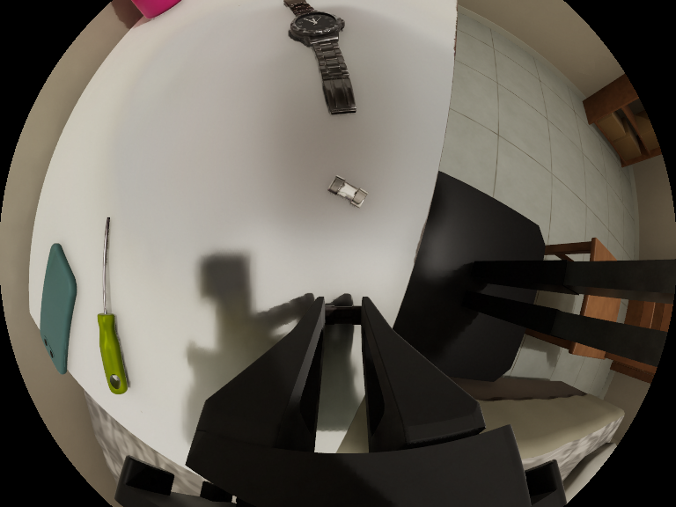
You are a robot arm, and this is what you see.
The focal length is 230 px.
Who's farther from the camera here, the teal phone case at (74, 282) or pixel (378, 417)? I think the teal phone case at (74, 282).
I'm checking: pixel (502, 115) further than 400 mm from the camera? Yes
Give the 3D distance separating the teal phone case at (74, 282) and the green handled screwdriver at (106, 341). Estimated: 84 mm.
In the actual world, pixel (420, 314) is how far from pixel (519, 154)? 1063 mm or so.
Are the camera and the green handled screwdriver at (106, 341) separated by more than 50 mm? Yes
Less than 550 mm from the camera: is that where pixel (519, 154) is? No
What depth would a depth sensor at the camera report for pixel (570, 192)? It's roughly 918 mm from the lens.
